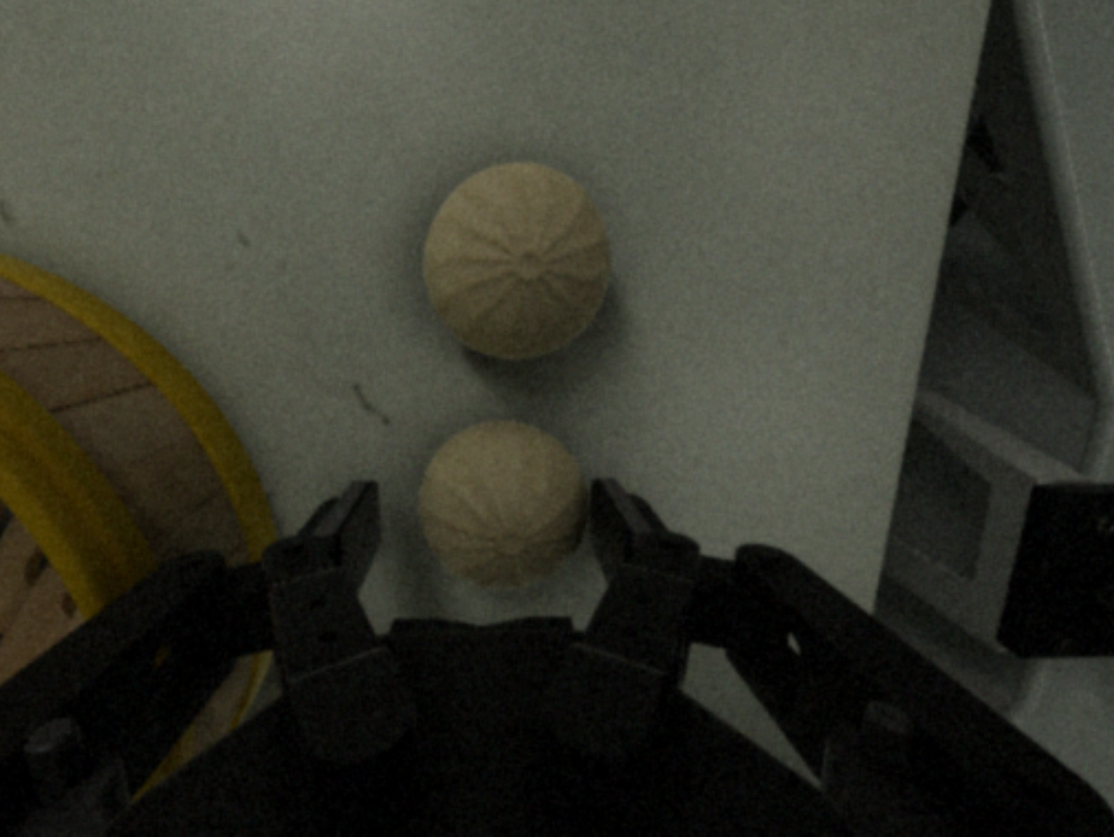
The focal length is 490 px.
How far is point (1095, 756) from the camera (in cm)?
21.8
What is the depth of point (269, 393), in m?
0.159
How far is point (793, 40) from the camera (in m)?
0.141
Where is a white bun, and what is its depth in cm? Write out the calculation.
Position in the image: (533, 490)
Opposite edges: (442, 445), (563, 565)
Apparent span = sqrt((563 - 442)**2 + (565 - 445)**2) = 170 px
Actual span ~ 4.9 cm
Distance from the camera = focal length * actual span / apparent span = 490 * 4.9 / 170 = 14.1 cm
